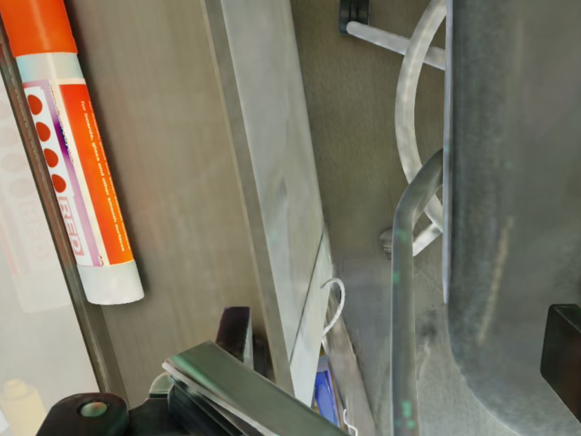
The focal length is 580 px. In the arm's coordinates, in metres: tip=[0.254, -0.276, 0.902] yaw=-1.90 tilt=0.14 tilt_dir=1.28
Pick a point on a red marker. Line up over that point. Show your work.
Red marker: pixel (79, 202)
Going straight down, the gripper lands at: (374, 88)
Error right in the picture ≈ -0.116 m
Error up in the picture ≈ 0.020 m, ignoring height (the point only appears below the landing spot because of the viewpoint)
Picture right, in the arm's axes = (cos(yaw), sin(yaw)) = (cos(-1.90), sin(-1.90)) = (-0.323, -0.946)
Picture up, in the arm's axes = (-sin(yaw), cos(yaw)) = (0.946, -0.323)
Move = error right * picture right + error up * picture up = -0.116 * (-0.323, -0.946) + 0.020 * (0.946, -0.323) = (0.056, 0.103) m
Target = tip + move = (0.254, -0.276) + (0.056, 0.103) = (0.310, -0.173) m
Distance to move = sqrt(0.056^2 + 0.103^2) = 0.117 m
Lined up to begin with (within 0.02 m)? 0.117 >= 0.02, so no
